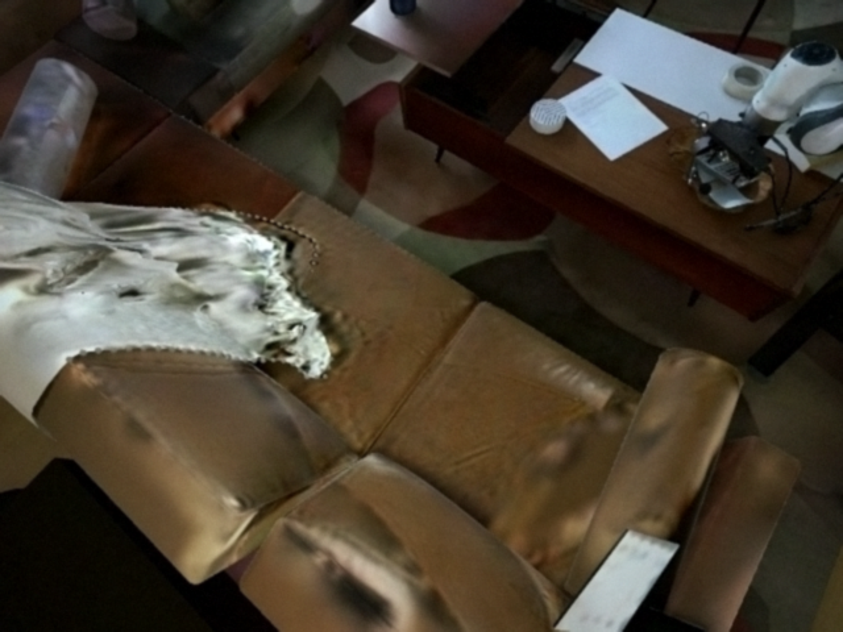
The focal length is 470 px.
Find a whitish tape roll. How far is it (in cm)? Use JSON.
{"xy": [758, 77], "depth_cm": 143.8}
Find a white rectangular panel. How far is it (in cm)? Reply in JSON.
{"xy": [638, 557], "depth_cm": 83.8}
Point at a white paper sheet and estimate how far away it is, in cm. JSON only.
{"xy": [606, 117], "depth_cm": 145.5}
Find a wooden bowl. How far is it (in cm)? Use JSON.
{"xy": [751, 192], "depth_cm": 128.4}
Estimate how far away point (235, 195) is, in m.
1.437
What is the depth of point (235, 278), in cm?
122.9
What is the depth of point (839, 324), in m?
1.460
